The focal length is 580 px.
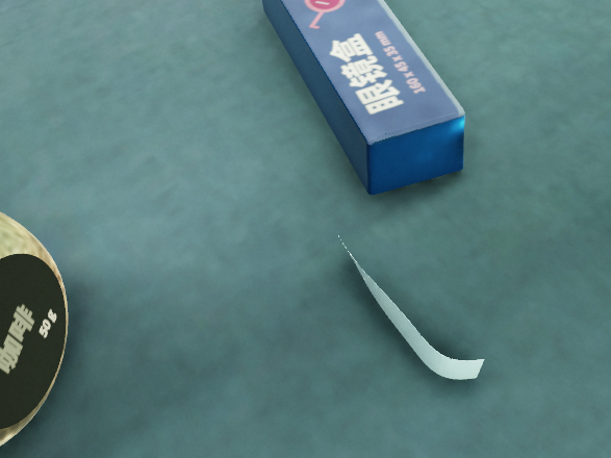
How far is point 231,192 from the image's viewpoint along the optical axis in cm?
27.3

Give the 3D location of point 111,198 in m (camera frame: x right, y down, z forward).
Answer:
(-0.092, -0.015, 0.278)

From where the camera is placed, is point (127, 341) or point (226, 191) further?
point (226, 191)

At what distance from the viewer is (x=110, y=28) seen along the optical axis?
0.356 meters

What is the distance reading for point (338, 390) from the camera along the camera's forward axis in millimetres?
214

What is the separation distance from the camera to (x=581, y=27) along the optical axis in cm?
31.4

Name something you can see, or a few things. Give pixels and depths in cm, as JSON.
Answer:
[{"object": "curved strip", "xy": [432, 356], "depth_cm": 20.6}, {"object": "dark blue long box", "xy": [406, 126], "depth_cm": 23.6}]

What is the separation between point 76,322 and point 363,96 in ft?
0.502

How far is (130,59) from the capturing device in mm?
337

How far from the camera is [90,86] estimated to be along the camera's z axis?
0.327m

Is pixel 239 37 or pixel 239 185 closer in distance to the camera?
pixel 239 185

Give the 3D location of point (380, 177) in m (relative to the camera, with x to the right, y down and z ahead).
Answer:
(0.032, -0.022, 0.253)

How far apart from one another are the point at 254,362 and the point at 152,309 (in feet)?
0.166

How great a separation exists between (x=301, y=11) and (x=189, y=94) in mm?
75

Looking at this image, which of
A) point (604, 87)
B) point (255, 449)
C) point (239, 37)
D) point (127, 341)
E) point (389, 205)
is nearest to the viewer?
point (255, 449)

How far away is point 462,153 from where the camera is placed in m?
0.257

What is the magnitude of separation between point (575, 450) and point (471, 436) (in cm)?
3.4

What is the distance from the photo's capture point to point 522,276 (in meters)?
0.234
